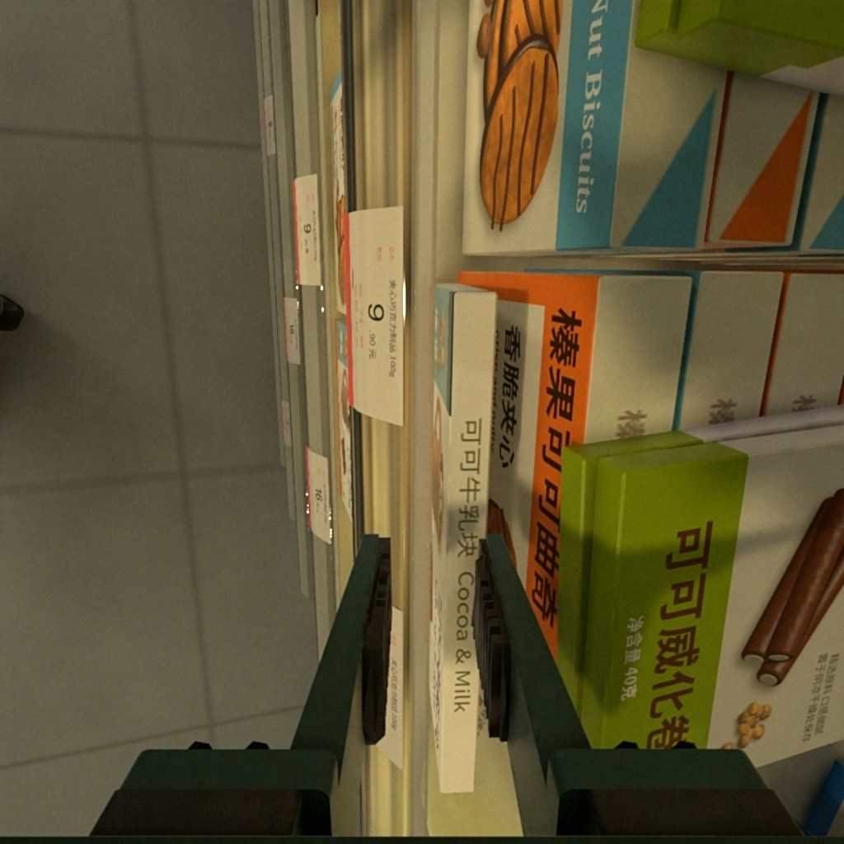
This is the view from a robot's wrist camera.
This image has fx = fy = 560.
The shelf price rail @ [371, 72] lies ahead of the gripper tips, along the gripper axis, by 3.8 inches.
The TCP must translate sideways to align with the shelf price rail @ [371, 72], by 0.8 inches to the left.
To face point [435, 818] head-on, the hand should translate 0.1 inches to the right and 6.3 inches down.
To be level with point [435, 818], the gripper must still advance 2.4 inches.
The lateral offset of point [372, 375] from the gripper fingertips is 0.9 inches to the left.
